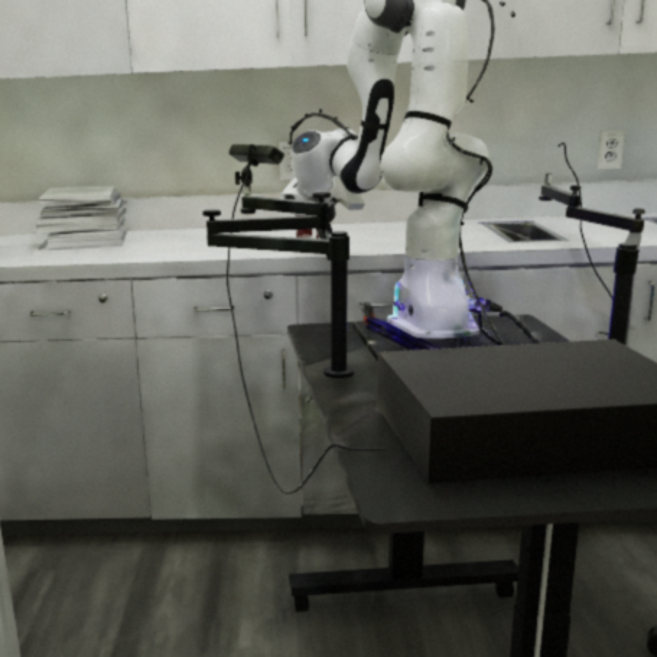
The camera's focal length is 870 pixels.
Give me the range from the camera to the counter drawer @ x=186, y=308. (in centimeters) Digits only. 234
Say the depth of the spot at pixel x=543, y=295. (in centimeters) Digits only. 238
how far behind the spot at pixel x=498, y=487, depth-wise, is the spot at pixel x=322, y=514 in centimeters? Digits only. 138
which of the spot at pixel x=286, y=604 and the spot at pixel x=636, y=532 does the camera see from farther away spot at pixel x=636, y=532
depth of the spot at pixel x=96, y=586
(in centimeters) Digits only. 230
